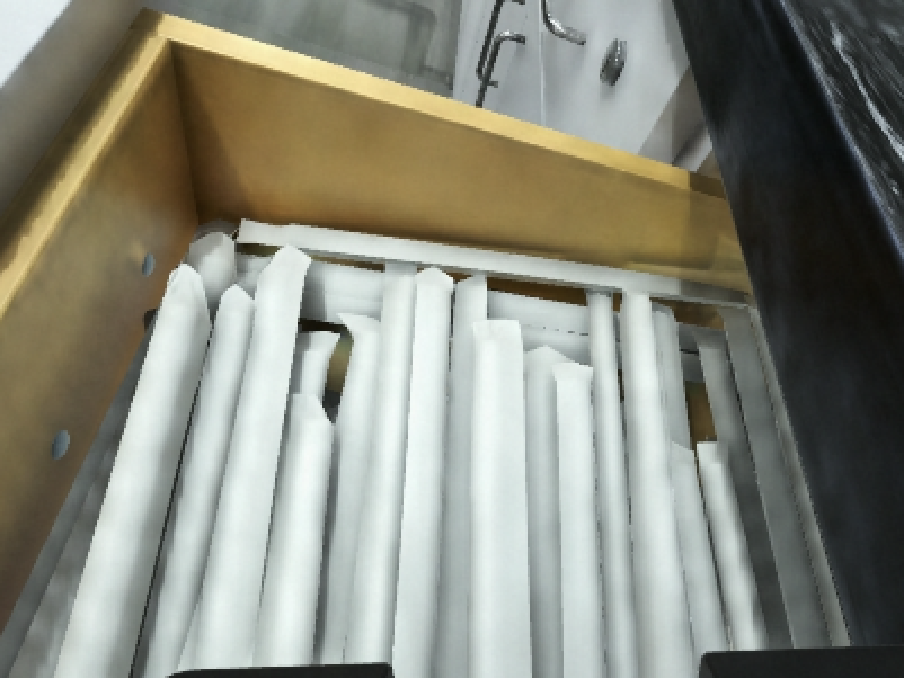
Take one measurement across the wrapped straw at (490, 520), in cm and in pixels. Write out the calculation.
True size ~ 1.8 cm
Edge pixels: (468, 520), (526, 520)
Apparent size = 526 - 468 = 58 px
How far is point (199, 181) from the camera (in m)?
0.23
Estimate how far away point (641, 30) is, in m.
0.30
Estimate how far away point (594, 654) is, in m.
0.18
